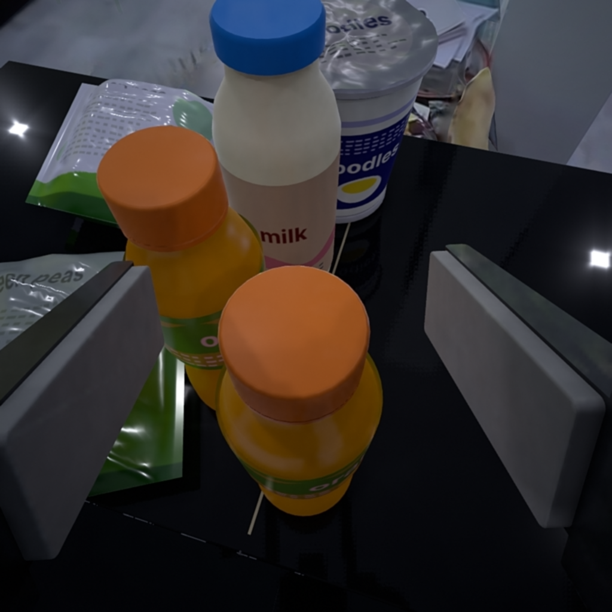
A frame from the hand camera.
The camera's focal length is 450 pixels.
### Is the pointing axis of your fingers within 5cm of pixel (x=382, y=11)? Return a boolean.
False

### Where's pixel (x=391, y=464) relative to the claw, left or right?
It's right for pixel (x=391, y=464).

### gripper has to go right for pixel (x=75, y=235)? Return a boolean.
False

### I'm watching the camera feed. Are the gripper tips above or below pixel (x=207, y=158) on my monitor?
The gripper tips appear below pixel (x=207, y=158) in the image.

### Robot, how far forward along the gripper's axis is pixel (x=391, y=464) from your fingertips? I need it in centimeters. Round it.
9cm ahead.

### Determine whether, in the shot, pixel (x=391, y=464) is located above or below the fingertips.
Pixel (x=391, y=464) appears below the fingertips in the shot.

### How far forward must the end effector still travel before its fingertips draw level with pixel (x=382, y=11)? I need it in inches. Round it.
About 8in along the axis.

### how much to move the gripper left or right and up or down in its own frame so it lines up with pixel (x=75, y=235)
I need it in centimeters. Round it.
Go 15cm left and 5cm down.

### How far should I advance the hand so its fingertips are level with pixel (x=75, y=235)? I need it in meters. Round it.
I'd say 0.22m.

